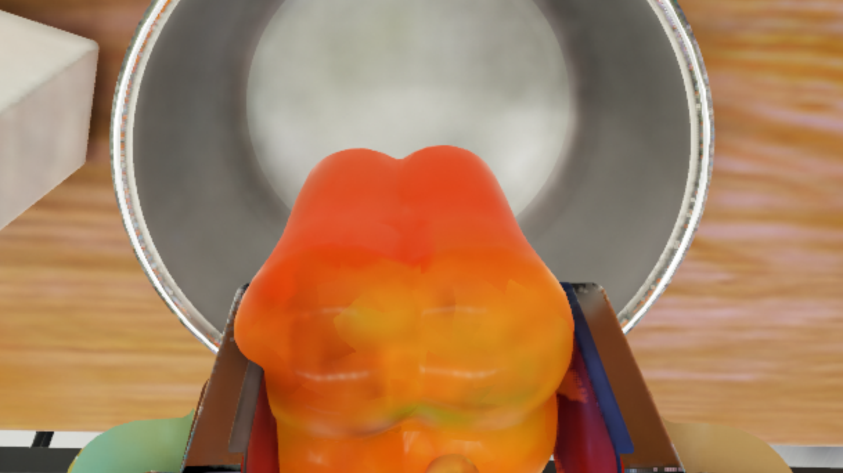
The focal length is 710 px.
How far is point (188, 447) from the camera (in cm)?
7.4
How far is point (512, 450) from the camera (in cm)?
9.3
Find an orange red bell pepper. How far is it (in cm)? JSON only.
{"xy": [424, 251], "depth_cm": 8.9}
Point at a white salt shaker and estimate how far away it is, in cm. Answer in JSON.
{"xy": [18, 101], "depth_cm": 14.3}
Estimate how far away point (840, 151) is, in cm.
19.1
